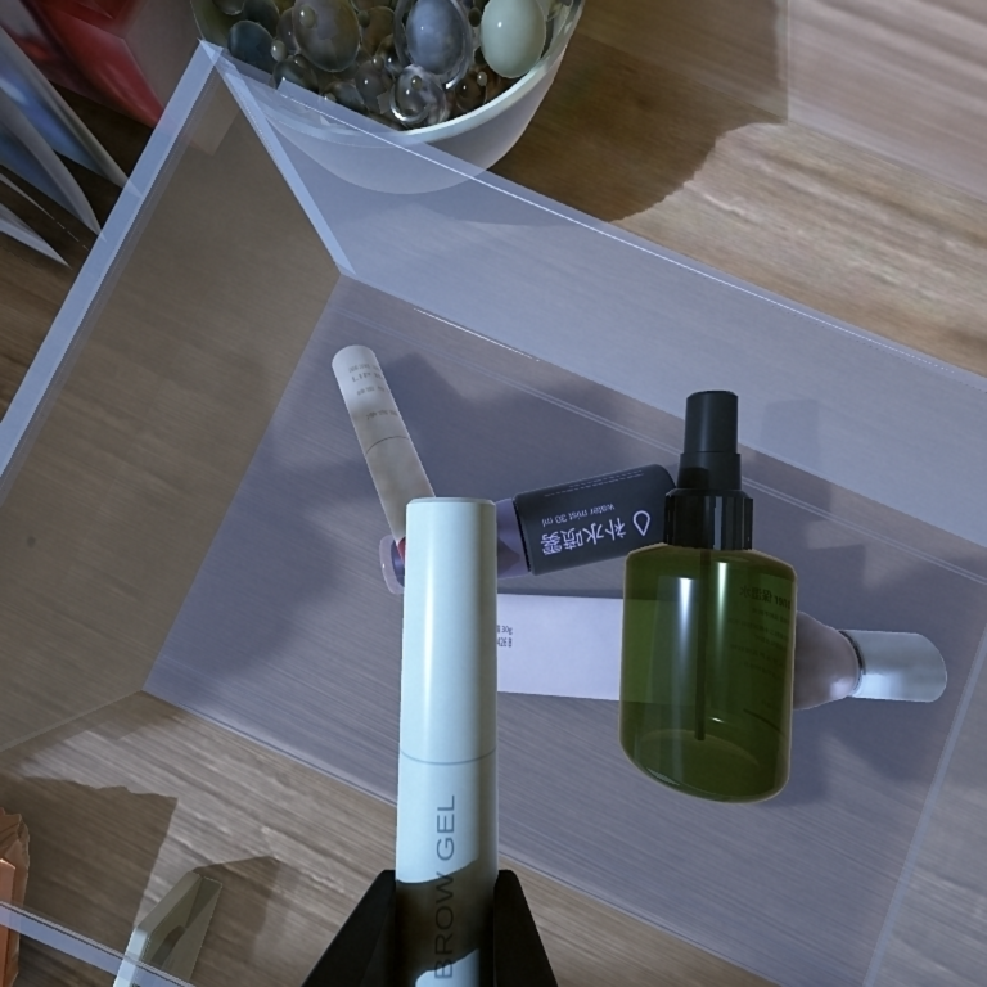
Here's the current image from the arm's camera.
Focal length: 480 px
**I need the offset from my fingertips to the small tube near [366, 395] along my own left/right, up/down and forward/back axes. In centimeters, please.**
left by 3.2 cm, then up by 8.1 cm, then forward by 9.0 cm

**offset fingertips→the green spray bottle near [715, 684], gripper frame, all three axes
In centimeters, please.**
right by 5.8 cm, then up by 1.4 cm, then forward by 3.8 cm

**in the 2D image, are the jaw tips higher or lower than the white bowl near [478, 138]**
lower

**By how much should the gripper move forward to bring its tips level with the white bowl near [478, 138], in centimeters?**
about 8.4 cm

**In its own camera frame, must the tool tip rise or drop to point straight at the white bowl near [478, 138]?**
up

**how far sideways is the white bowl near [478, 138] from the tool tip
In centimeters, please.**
right by 0.3 cm

